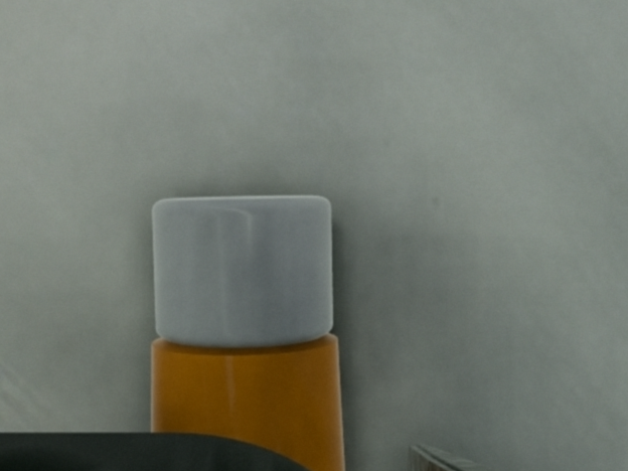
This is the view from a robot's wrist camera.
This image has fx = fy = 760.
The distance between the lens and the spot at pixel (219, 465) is 1.9cm.
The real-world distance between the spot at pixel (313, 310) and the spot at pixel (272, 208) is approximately 2.0cm.
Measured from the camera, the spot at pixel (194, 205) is 13.0cm away.
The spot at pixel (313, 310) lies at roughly 13.5cm from the camera.
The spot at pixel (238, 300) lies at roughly 13.0cm from the camera.
